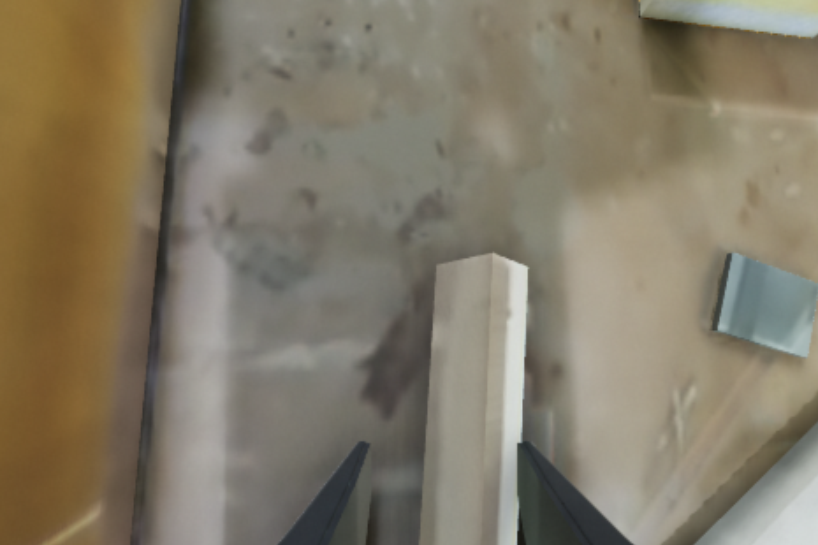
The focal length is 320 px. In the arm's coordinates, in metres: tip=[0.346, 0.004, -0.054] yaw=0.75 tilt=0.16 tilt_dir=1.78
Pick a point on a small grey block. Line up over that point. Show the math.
Small grey block: at (744, 287)
Going straight down, the gripper lands at: (438, 451)
Offset right in the image ≈ 0.085 m
Offset up in the image ≈ 0.041 m
Image right, in the arm's axes = (cos(yaw), sin(yaw)) = (cos(0.75), sin(0.75)) = (0.732, 0.682)
Image up, in the arm's axes = (-sin(yaw), cos(yaw)) = (-0.682, 0.732)
Move = offset right × image right + offset up × image up = 0.085 × (0.732, 0.682) + 0.041 × (-0.682, 0.732) = (0.034, 0.088) m
New position = tip + move = (0.346, 0.004) + (0.034, 0.088) = (0.380, 0.092) m
Length of the move = √(0.034² + 0.088²) = 0.094 m
Lined up to begin with (within 0.02 m)? 0.094 ≥ 0.02, so no
